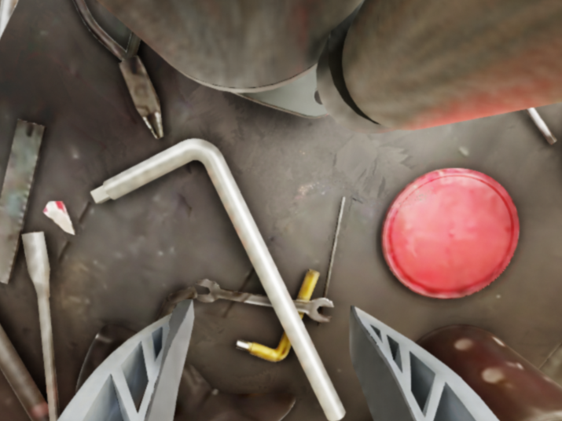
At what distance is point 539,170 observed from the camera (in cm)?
36.8

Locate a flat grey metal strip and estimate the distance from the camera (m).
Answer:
[16, 176], 0.350 m

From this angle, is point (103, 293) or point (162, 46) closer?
point (162, 46)

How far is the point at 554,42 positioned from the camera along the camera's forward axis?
6.1 centimetres

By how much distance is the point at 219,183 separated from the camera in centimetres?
34.1

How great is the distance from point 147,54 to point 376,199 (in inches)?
8.72

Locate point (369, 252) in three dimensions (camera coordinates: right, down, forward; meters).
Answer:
(0.075, 0.037, 0.373)

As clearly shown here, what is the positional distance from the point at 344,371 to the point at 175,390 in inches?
11.56

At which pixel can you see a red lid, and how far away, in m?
(431, 232), 0.364 m

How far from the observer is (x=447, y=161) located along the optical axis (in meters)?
0.365

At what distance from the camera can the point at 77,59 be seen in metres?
0.345

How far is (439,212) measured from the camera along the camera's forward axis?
0.362 meters

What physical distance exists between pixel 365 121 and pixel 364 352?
9.4 cm

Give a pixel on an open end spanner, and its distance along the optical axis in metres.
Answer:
(212, 286), 0.368 metres

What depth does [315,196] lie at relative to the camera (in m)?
0.365

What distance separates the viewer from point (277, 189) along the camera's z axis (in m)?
0.363

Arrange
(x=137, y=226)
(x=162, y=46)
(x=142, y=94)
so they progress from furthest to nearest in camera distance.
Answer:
(x=137, y=226) → (x=142, y=94) → (x=162, y=46)

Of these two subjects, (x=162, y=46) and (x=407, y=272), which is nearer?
(x=162, y=46)

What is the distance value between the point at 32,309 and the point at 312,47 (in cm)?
34.5

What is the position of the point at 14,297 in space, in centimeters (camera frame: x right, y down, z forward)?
(-24.4, 7.9, 36.9)
